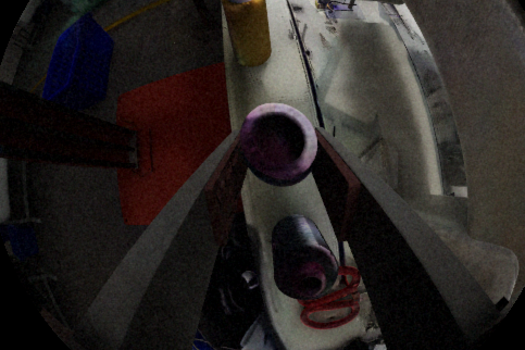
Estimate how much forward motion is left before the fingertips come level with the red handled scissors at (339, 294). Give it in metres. 0.03 m.
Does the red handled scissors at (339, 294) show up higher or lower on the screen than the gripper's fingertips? Lower.
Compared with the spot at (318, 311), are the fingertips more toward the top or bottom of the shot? Top.
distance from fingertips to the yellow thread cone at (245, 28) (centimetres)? 13 cm.
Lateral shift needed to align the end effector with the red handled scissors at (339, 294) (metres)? 0.08 m to the right.
